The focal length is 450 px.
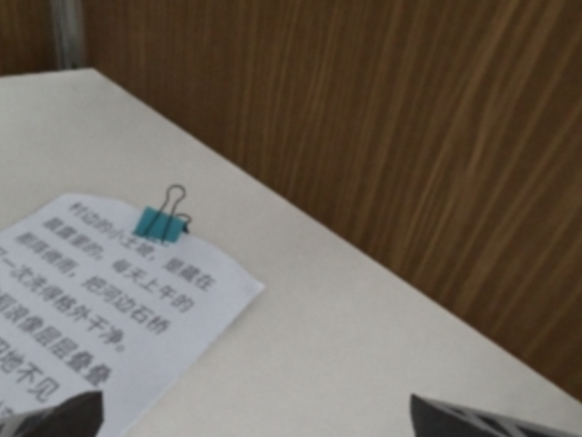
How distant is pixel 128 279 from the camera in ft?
1.115

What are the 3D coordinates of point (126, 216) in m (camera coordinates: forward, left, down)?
(0.399, 0.151, 0.000)

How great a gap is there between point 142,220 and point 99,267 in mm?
60

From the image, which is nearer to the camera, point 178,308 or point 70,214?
point 178,308

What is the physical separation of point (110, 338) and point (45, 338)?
0.041 meters

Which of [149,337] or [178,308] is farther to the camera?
[178,308]

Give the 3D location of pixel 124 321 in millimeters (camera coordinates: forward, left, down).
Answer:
(306, 119, 73)

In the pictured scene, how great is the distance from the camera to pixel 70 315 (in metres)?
0.301

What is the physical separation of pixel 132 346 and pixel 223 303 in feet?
0.241

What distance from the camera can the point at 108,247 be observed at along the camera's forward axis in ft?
1.204

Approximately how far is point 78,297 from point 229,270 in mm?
115

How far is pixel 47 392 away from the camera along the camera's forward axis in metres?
0.251

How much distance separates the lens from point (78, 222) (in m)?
0.384

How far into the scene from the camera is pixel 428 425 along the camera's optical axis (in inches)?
4.14

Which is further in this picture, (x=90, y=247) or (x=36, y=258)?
(x=90, y=247)

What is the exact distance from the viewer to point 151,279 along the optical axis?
34.3 centimetres

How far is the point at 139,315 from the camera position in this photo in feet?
1.024
